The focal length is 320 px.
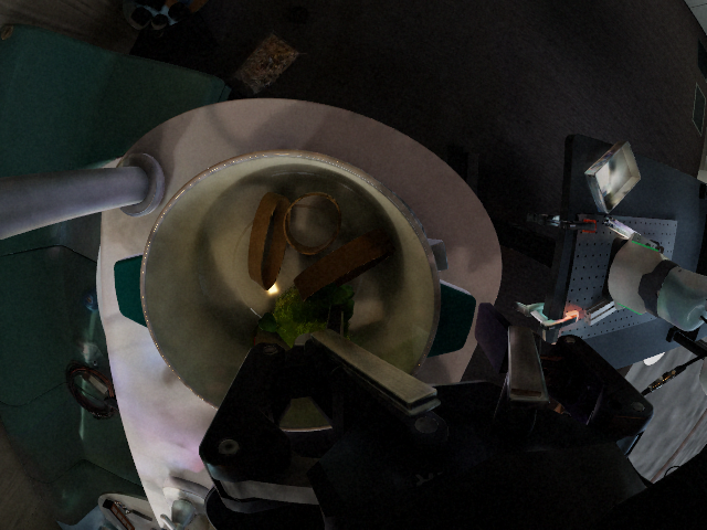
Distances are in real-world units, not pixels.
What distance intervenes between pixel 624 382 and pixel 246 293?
18.7 centimetres

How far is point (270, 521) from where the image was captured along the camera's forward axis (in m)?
0.205

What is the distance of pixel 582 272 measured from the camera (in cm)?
55.4

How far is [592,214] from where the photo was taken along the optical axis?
51.8 centimetres

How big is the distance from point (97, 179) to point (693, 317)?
77.4cm

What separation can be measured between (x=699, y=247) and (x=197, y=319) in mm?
1325

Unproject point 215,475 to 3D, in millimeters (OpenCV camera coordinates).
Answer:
(-34, 53, 61)

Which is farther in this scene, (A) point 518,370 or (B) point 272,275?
(B) point 272,275

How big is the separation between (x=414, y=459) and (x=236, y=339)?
0.140 m

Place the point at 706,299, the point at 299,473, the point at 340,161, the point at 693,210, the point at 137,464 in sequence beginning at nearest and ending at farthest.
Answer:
the point at 299,473 → the point at 340,161 → the point at 137,464 → the point at 706,299 → the point at 693,210

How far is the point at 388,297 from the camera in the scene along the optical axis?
179 mm

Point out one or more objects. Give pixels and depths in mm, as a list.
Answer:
- brown band [357, 255]: 146 mm

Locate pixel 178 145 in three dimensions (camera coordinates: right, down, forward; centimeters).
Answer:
(-11.2, -7.7, 17.1)

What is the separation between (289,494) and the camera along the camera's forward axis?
65 millimetres

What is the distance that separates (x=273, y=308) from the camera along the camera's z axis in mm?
177

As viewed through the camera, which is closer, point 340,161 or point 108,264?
point 340,161

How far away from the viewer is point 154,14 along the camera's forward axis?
28.98 inches

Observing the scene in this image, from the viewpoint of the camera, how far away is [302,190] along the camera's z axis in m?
0.160
